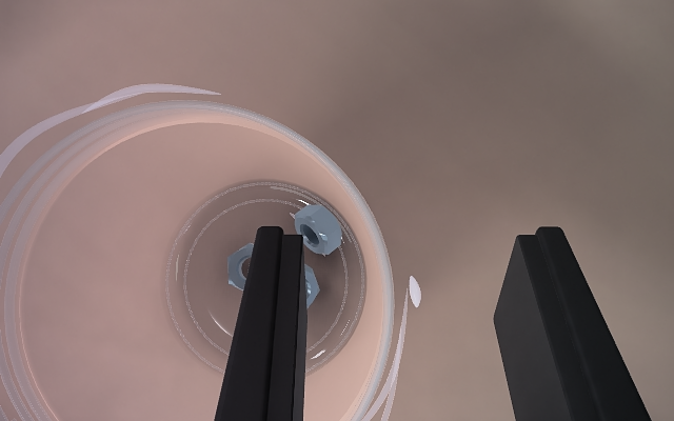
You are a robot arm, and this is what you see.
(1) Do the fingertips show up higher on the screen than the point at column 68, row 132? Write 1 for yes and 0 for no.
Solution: 0
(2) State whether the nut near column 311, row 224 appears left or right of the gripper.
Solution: left
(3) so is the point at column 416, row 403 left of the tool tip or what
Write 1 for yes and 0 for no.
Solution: 0
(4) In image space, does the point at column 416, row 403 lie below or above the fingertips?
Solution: below
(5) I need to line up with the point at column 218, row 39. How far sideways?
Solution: left 62 millimetres
